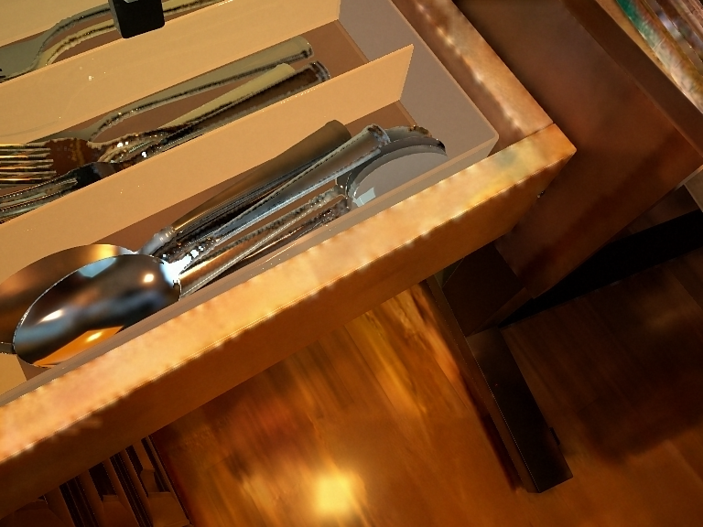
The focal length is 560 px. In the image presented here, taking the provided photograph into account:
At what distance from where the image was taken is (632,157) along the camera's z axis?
0.774 feet

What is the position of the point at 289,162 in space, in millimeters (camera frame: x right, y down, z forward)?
(-32, -53, 293)

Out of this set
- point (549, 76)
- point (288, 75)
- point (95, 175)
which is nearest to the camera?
point (549, 76)

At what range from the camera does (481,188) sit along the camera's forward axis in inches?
9.66

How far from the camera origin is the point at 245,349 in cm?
23.7

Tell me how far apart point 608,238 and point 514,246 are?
78 mm

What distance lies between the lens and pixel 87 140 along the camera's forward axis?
299 millimetres

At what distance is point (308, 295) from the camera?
8.71 inches

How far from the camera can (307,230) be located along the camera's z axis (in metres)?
0.284

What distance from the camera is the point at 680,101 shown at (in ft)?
0.713

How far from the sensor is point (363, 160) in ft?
0.955

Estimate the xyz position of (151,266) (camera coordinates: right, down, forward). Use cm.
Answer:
(-9.1, 0.1, 25.5)

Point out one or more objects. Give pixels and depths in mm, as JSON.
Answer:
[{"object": "silver spoon", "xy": [60, 327], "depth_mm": 230}, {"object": "small fork", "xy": [77, 148], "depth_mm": 289}, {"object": "large fork", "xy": [24, 54], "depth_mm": 317}, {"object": "dinner fork", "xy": [266, 58], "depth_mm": 331}]

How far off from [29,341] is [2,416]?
0.034 metres

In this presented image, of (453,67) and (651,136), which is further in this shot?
(453,67)

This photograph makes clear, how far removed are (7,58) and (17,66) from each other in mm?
11

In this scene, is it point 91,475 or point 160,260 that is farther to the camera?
point 91,475

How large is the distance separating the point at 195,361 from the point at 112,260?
69 mm
